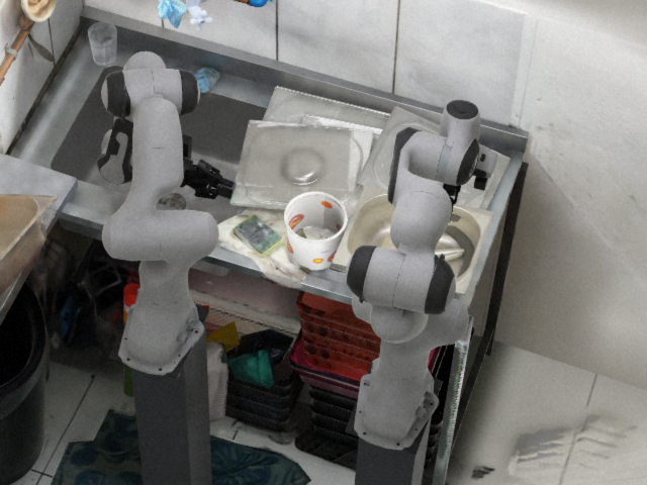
Q: Find the distance between the printed tub at (321, 218) and the large rectangular lid at (295, 108).
A: 0.36 m
Q: Could you tell me the width of the clear drinking glass at (108, 34)?
A: 0.07 m
Q: how long is the clear drinking glass at (108, 34) actually, not in the image
A: 0.12 m
Q: I want to know how far the large rectangular lid at (295, 108) is from the camera.
A: 4.55 m
